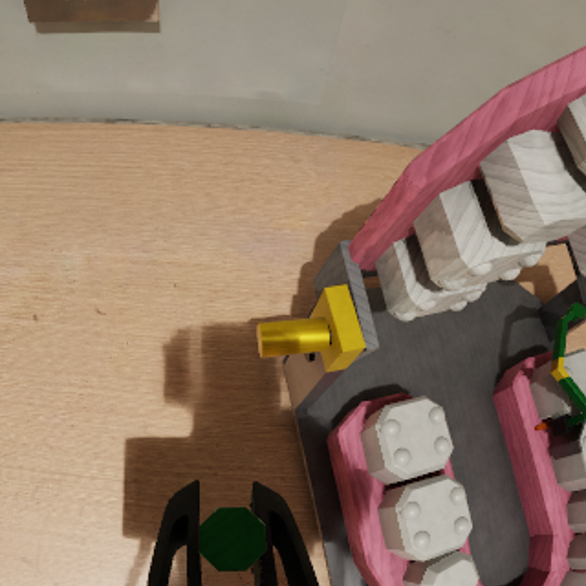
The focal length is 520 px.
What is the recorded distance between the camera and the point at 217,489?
27.7cm

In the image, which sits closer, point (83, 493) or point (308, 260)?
point (83, 493)

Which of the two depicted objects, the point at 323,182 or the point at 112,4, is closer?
the point at 112,4

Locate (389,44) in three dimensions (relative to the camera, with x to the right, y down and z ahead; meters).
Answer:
(0.069, -0.164, 0.321)

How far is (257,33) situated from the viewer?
0.311 m

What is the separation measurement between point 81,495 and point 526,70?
0.407 meters

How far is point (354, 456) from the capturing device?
26.4cm

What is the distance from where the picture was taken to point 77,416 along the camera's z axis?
0.916 feet

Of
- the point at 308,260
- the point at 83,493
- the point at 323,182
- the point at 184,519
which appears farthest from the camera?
the point at 323,182

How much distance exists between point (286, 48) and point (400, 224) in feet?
0.660

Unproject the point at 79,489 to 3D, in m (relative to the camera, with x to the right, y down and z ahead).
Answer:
(-0.116, 0.112, 0.262)

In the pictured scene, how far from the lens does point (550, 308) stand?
0.343 metres

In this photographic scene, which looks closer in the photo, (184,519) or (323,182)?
(184,519)

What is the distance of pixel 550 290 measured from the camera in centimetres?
37.5

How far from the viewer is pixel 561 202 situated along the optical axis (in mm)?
128

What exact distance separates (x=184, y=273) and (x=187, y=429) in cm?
10.0

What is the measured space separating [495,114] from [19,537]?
0.299 m

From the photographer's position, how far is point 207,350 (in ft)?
1.019

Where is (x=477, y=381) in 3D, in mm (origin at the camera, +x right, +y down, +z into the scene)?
(121, 57, 325)

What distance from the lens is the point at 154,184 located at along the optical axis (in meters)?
0.355

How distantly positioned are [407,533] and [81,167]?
319mm

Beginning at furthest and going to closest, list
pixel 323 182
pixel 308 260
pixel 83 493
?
pixel 323 182 → pixel 308 260 → pixel 83 493

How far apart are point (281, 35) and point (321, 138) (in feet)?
0.330
